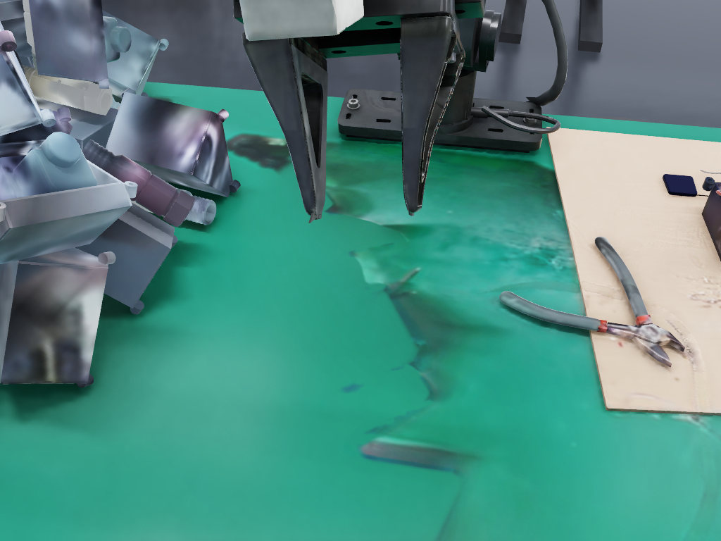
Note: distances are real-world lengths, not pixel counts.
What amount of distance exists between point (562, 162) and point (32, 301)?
47.9 centimetres

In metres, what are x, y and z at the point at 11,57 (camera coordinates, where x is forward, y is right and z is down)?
(0.432, -0.205, -0.125)

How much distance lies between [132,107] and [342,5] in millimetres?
455

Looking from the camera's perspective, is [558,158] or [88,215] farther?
[558,158]

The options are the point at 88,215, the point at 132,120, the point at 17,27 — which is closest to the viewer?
the point at 88,215

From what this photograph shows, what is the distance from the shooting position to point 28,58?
2.309ft

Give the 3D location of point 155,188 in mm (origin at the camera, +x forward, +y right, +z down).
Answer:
(565, -158, -63)

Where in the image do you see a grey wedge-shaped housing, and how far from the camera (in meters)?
[191, 138], 0.605 meters

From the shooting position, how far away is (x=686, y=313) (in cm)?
56.5

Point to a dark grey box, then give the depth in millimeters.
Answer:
(712, 203), 624 millimeters

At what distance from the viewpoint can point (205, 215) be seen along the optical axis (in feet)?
2.111

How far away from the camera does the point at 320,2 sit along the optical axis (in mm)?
208

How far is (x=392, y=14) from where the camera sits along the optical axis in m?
0.272

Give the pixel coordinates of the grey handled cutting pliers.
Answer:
(648, 341)

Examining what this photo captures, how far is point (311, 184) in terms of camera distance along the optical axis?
30.6 cm

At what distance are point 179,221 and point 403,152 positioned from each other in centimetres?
32.4

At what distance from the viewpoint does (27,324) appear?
47.6 centimetres

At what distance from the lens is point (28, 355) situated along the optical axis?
19.05 inches

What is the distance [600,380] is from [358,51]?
31.3 cm
